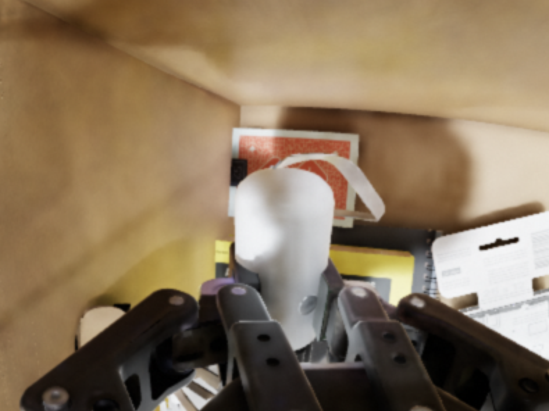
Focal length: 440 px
**Question:** At what distance from the camera does the blister pack located at <506, 271> appear (centimeters)?
**Answer:** ~28.4 cm

**Question:** From where the camera stands, is pixel <431, 406> or the folding umbrella located at <289, 278> closer?
**Answer:** pixel <431, 406>

**Question:** What is the distance between the camera and pixel <250, 152> (centimeters)?
**Answer:** ~31.9 cm

**Question:** Could you work out the distance between the blister pack located at <506, 271> and pixel <312, 257> (centimeters)?
**Answer:** ~21.4 cm

**Question:** Pixel <250, 152> to the folding umbrella located at <289, 278>, how far (centimeters)?
**Answer:** ~19.1 cm

**Question:** What's the camera depth reading for pixel <7, 42> (centimeters)?
**Answer:** ~9.8 cm

